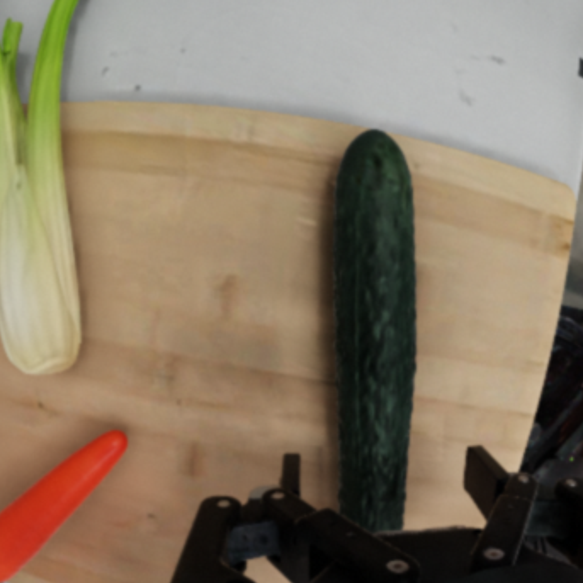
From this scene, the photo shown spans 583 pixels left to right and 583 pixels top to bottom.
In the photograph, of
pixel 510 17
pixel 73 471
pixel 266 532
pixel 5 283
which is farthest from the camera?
pixel 510 17

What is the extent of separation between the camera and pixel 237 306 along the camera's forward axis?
0.236 m

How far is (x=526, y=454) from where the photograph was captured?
521mm

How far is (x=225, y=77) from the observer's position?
9.92 inches

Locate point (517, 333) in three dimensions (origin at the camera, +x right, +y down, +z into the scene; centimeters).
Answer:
(12.9, 2.2, 23.0)

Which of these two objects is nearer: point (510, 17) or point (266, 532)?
point (266, 532)

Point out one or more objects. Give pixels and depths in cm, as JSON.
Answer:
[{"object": "dark green cucumber", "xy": [369, 337], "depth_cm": 19.4}, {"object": "orange carrot", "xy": [53, 497], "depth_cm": 21.8}, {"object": "green celery", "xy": [31, 218], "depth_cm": 20.7}]

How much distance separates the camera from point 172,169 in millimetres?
235

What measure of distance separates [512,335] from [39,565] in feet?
1.188

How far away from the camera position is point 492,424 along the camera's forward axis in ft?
0.763

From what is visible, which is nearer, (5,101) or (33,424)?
(5,101)

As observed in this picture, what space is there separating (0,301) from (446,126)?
10.50 inches

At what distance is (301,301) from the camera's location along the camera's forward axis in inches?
9.25

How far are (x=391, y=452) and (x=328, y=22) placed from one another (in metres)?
0.254

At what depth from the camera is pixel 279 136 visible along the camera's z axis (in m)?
0.232

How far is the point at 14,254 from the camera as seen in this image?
0.650 feet

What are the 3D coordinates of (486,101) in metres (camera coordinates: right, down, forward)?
(0.119, -0.124, 0.246)

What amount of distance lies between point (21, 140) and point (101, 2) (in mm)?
121
